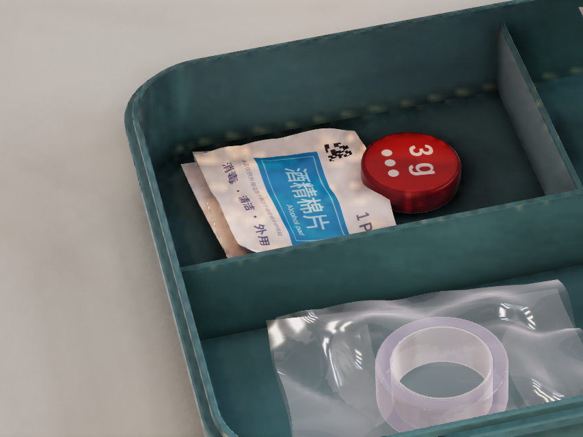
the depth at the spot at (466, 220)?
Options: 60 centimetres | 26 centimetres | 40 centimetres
60 centimetres
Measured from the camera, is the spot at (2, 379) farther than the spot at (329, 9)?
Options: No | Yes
No
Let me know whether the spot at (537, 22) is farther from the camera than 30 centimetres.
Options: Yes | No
Yes
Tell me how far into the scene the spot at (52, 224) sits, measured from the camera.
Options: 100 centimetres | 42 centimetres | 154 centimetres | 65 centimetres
65 centimetres
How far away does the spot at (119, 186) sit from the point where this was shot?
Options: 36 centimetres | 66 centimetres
66 centimetres
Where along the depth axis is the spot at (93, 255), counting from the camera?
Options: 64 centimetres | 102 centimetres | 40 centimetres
64 centimetres
